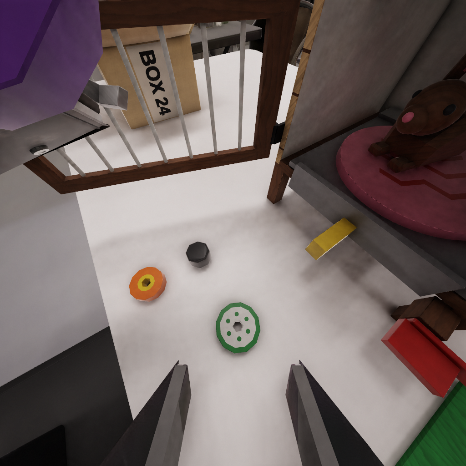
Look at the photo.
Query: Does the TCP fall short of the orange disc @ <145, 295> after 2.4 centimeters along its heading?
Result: Yes
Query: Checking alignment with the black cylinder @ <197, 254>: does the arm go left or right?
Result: left
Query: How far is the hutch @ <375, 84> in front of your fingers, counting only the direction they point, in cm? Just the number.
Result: 14.4
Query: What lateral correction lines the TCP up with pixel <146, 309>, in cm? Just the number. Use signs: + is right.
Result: -8.2
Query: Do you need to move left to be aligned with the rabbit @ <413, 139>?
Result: No
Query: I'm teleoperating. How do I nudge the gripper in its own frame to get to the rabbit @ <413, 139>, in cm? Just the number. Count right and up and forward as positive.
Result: 13.2, 13.3, 7.7
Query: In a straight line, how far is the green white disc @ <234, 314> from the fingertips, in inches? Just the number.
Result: 1.9
